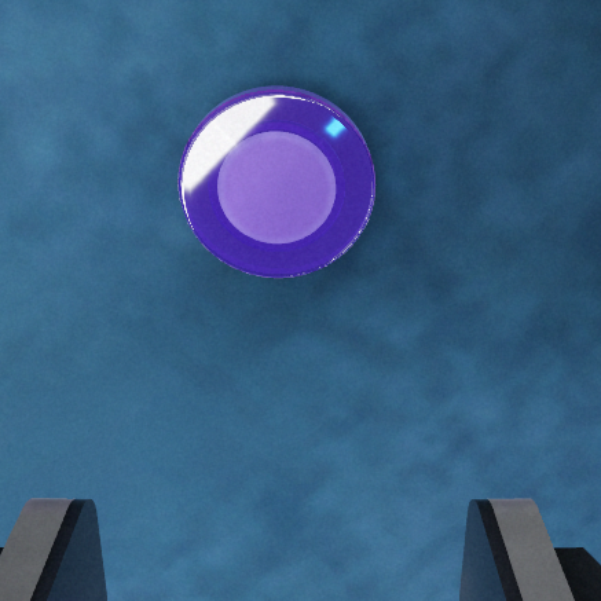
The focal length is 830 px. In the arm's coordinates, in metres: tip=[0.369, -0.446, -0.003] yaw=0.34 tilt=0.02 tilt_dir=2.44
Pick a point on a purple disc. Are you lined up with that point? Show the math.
Purple disc: at (260, 147)
Going straight down, the gripper lands at: (292, 357)
Gap right in the picture ≈ -0.004 m
Gap up in the picture ≈ 0.040 m
Picture right, in the arm's axes = (cos(yaw), sin(yaw)) = (cos(0.34), sin(0.34)) = (0.943, 0.333)
Picture up, in the arm's axes = (-sin(yaw), cos(yaw)) = (-0.333, 0.943)
Move = gap right × picture right + gap up × picture up = -0.004 × (0.943, 0.333) + 0.040 × (-0.333, 0.943) = (-0.017, 0.036) m
New position = tip + move = (0.369, -0.446) + (-0.017, 0.036) = (0.352, -0.410) m
Length of the move = √((-0.017)² + 0.036²) = 0.040 m
Lined up (within 0.02 m)? 0.040 ≥ 0.02, so no
